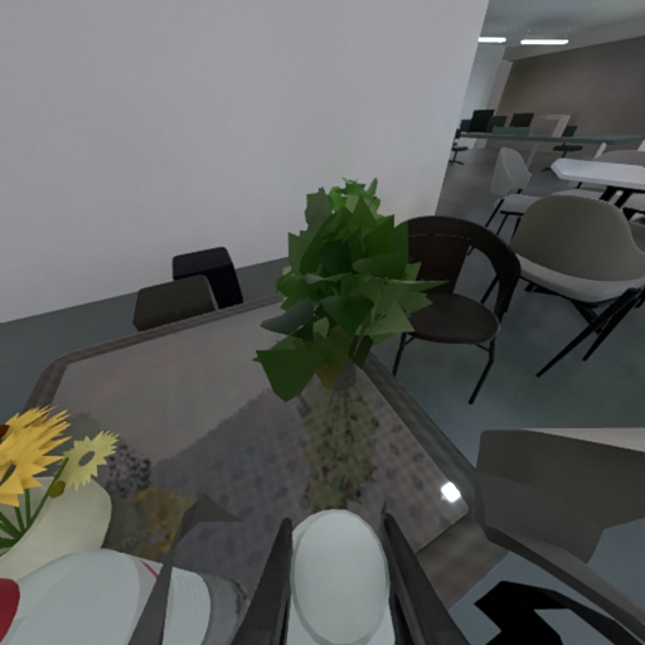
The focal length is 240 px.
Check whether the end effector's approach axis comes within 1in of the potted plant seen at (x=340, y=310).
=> No
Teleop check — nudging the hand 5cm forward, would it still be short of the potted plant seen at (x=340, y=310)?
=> Yes
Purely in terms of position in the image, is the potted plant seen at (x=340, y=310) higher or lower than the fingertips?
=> Higher
